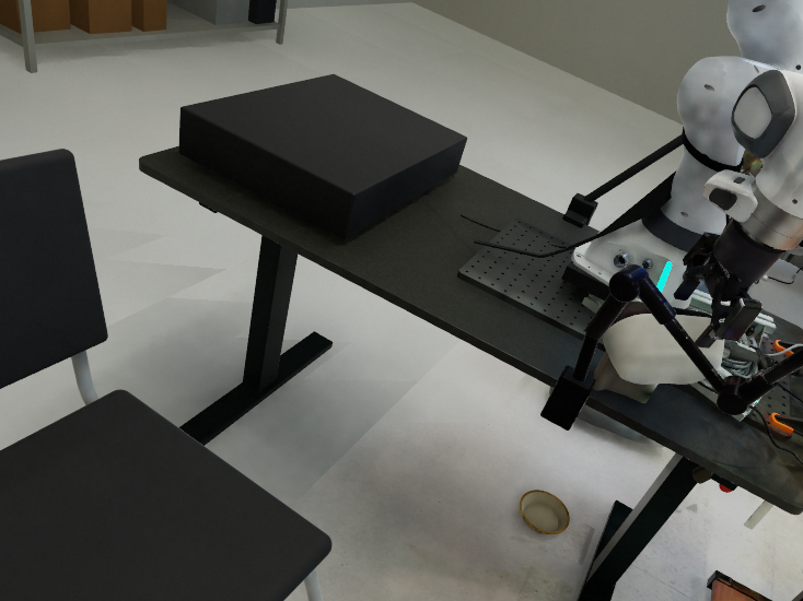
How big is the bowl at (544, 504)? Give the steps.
True span ≈ 12.6 cm
Edge pixels: (520, 511), (568, 511)
Apparent span = 568 - 520 = 48 px
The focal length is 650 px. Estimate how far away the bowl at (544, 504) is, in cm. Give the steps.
Distance = focal length × true span / apparent span = 650 × 12.6 / 48 = 170.6 cm
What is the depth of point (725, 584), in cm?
164.8
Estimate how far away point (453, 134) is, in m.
1.397
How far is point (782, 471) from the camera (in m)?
0.980
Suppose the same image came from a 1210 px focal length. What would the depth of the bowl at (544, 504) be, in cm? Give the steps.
Distance = focal length × true span / apparent span = 1210 × 12.6 / 48 = 317.6 cm
